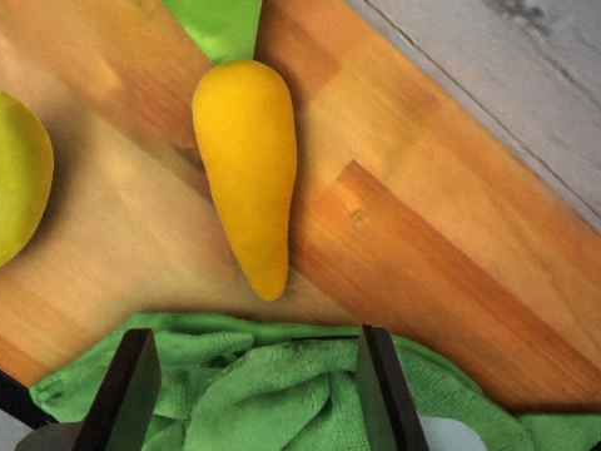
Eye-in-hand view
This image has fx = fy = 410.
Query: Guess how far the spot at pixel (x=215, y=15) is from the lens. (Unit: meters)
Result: roughly 0.149 m
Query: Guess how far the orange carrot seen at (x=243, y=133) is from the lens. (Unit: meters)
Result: roughly 0.156 m
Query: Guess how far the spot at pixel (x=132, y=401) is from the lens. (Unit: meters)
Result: roughly 0.094 m
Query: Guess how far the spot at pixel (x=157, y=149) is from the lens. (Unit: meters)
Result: roughly 0.189 m
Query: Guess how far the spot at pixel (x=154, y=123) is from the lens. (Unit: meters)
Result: roughly 0.187 m
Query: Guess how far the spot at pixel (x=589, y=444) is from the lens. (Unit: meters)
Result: roughly 0.221 m
